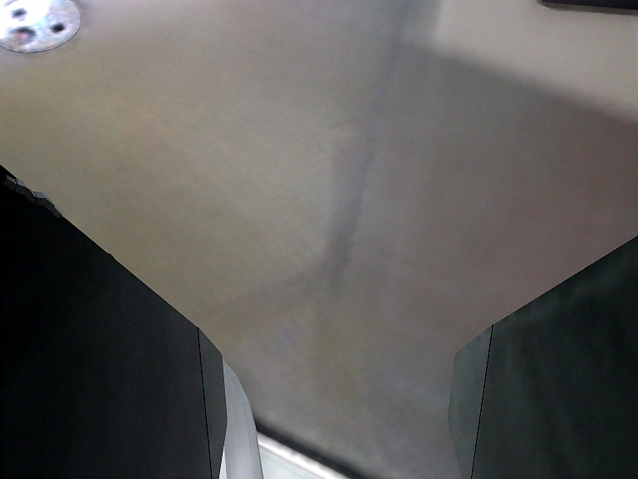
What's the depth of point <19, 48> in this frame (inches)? ~6.8 in.
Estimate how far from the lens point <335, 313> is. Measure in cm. ~13.4 cm.
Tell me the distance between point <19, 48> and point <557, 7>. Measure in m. ~0.152 m.
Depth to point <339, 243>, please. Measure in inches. ~5.6 in.
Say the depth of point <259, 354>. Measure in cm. ~12.8 cm.
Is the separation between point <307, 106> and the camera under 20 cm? Yes.
